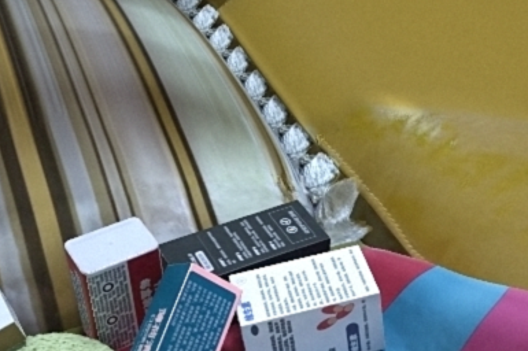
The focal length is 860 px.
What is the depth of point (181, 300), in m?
0.388
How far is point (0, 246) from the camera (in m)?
0.441
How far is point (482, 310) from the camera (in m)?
0.389
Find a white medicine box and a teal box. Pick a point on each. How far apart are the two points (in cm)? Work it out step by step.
White medicine box: at (320, 306), depth ≈ 40.2 cm
Teal box: at (200, 314), depth ≈ 39.4 cm
Difference across the image ≈ 5.5 cm
Depth difference = 40.2 − 39.4 = 0.8 cm
Total distance = √(difference across the image² + depth difference²) = √(5.5² + 0.8²) = 5.6 cm
